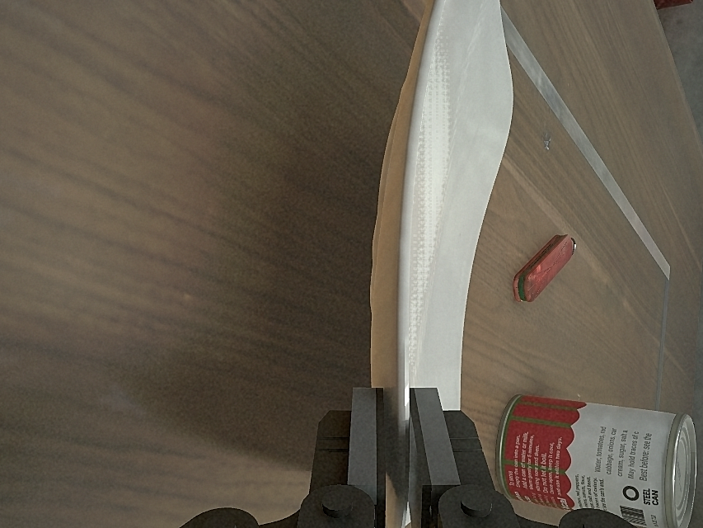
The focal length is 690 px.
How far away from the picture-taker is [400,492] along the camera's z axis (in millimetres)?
143

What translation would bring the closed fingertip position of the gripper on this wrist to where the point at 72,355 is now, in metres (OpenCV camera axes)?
(-0.087, -0.013, 0.043)

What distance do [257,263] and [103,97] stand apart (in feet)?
0.262

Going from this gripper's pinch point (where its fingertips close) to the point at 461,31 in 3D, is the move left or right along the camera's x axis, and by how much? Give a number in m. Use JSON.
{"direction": "right", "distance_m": 0.033}

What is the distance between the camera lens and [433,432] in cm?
13.4

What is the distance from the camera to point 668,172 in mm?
825

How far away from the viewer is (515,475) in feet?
1.362

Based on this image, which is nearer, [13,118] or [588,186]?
[13,118]

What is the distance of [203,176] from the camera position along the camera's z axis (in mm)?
231

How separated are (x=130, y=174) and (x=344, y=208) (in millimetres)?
108

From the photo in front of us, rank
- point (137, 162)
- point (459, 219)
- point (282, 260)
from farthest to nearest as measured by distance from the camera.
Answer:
point (459, 219) → point (282, 260) → point (137, 162)

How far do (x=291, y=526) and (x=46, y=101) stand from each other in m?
0.134

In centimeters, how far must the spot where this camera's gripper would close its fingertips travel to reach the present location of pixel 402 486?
1.1

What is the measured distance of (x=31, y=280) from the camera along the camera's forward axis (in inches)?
7.22

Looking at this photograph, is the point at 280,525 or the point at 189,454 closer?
the point at 280,525

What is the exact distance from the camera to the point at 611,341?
62.8 cm

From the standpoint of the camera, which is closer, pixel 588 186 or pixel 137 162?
pixel 137 162

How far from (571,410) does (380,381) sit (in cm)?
29.2

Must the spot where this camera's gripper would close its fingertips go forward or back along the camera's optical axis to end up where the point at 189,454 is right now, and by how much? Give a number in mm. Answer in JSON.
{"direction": "forward", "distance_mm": 77}

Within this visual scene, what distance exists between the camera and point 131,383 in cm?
20.9

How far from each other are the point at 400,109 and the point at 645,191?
638mm

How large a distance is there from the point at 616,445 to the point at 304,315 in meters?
0.215

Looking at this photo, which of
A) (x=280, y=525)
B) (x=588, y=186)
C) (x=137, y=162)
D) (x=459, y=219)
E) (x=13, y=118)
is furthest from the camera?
(x=588, y=186)

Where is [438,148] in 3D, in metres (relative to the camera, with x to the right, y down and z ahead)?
(0.034, -0.045, 0.273)

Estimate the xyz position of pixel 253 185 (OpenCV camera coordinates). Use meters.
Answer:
(-0.035, -0.028, 0.251)

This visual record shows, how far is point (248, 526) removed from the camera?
4.23 inches

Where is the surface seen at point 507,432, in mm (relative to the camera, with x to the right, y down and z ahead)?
(95, 103, 421)
